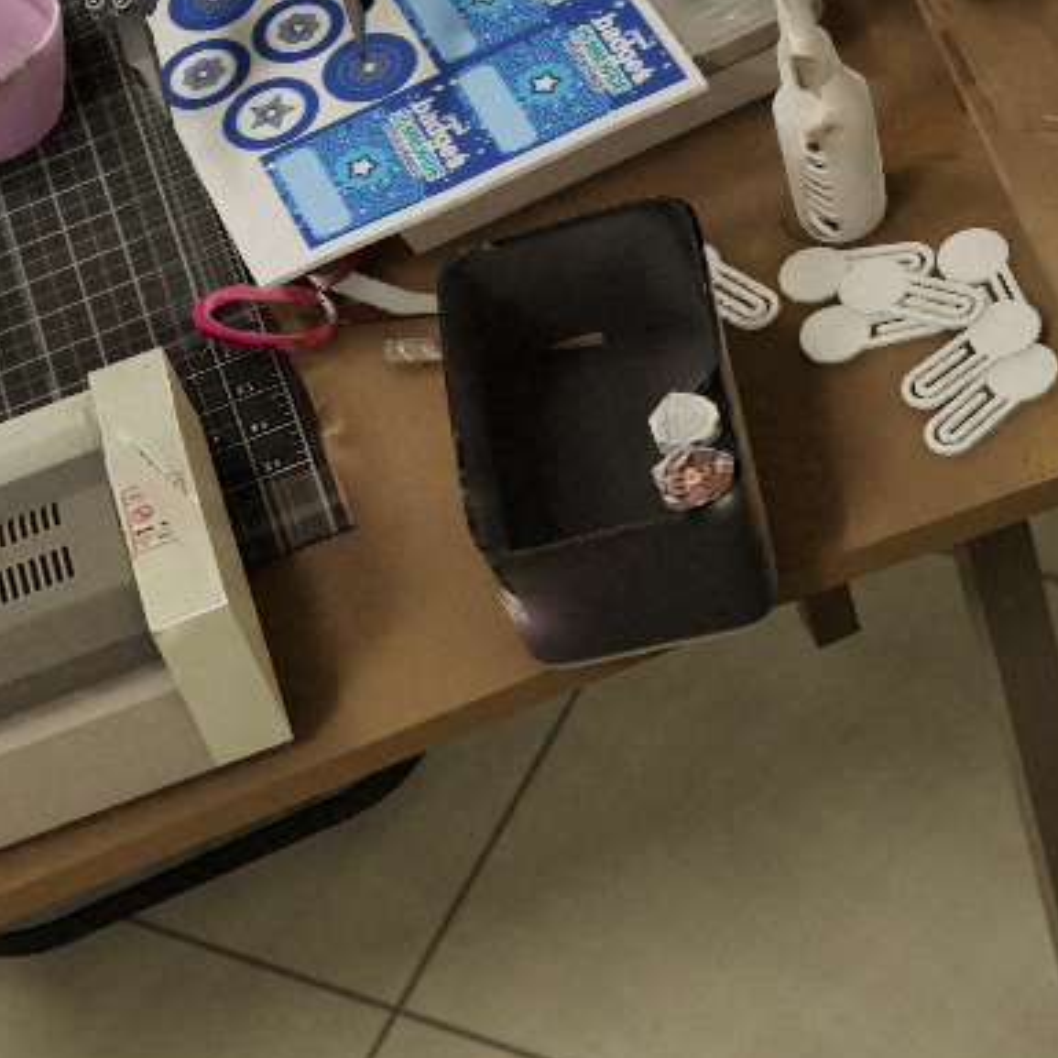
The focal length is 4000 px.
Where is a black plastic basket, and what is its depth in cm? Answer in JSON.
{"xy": [586, 482], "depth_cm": 175.1}
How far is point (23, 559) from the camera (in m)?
1.684
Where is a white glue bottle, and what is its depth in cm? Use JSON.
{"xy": [850, 210], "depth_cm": 177.2}
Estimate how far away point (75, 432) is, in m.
1.776
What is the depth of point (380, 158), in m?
1.826
